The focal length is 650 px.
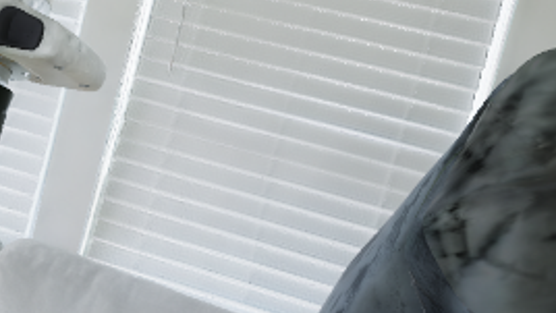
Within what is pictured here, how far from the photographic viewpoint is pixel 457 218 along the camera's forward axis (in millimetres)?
600

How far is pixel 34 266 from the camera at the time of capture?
4.912ft

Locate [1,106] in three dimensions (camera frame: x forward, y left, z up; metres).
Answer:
(0.358, 0.163, 0.029)

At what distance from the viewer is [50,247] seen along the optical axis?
1.558m

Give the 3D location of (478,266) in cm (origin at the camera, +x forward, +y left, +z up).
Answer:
(57.2, -15.1, -8.6)

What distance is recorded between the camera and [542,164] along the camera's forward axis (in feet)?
1.880

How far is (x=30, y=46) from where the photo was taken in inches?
12.63

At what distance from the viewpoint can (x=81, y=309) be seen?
1478mm

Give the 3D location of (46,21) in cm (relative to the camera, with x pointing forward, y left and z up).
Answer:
(32.4, 12.2, 7.1)

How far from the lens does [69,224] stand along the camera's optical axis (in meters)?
1.705

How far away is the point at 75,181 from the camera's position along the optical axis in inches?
66.83

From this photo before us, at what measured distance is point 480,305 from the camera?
556mm
